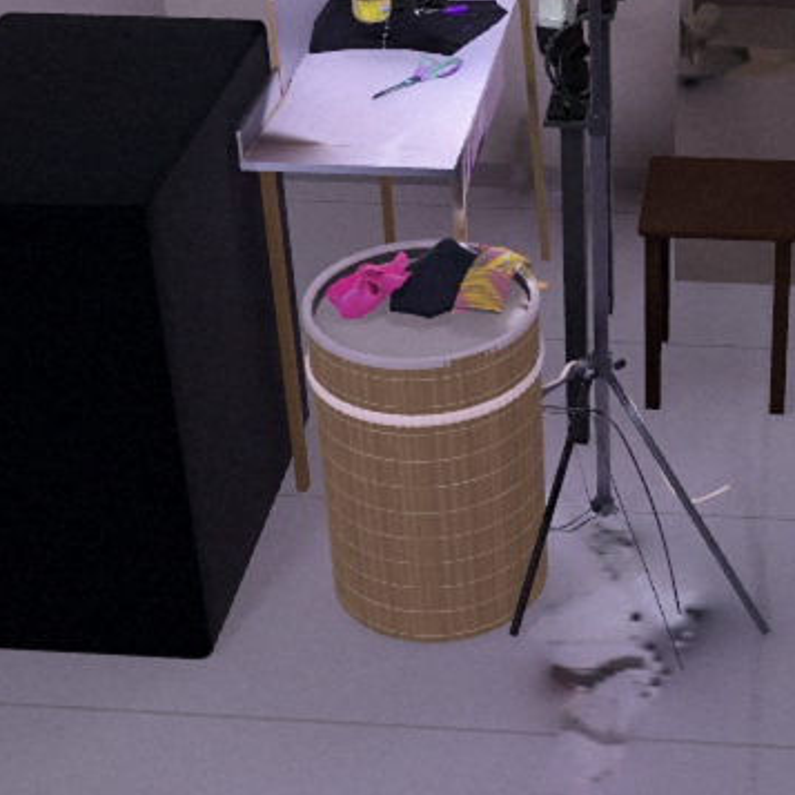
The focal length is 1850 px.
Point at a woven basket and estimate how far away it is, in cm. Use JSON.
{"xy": [448, 488], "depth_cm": 308.5}
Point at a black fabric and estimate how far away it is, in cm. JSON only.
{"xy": [339, 34], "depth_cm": 366.2}
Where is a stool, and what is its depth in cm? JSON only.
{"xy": [767, 199], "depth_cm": 374.2}
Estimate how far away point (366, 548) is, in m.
3.18
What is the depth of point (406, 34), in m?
3.66
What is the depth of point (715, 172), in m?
3.84
